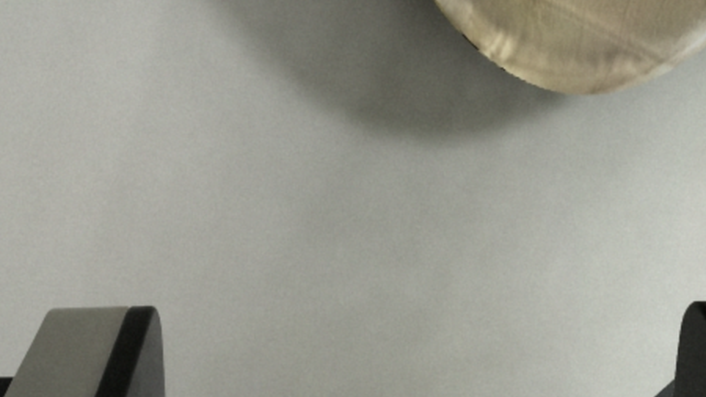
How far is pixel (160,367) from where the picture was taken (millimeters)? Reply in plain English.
Approximately 71 mm.
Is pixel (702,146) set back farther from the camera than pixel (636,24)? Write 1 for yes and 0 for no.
1
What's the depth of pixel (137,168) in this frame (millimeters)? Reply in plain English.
Roughly 257 mm from the viewpoint.
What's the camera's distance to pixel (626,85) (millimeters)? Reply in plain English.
324 mm.
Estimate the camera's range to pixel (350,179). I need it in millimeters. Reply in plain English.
It's 303 mm away.
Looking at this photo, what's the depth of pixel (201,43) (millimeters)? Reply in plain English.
The camera is 256 mm from pixel (201,43).
